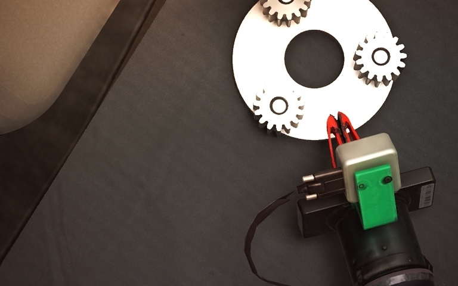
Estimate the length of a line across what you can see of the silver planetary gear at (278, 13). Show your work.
Physical size ≈ 3.8 cm
Opposite edges: (262, 13), (307, 13)
Apparent size = 307 − 262 = 45 px
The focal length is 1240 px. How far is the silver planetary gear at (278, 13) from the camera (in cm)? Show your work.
Distance from the camera = focal length × physical size / apparent size = 1240 × 3.8 / 45 = 104.7 cm
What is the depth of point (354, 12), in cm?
104.9
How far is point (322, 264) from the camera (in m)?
1.03
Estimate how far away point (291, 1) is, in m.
1.03
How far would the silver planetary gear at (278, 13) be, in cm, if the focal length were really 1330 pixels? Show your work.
Distance from the camera = focal length × physical size / apparent size = 1330 × 3.8 / 45 = 112.3 cm
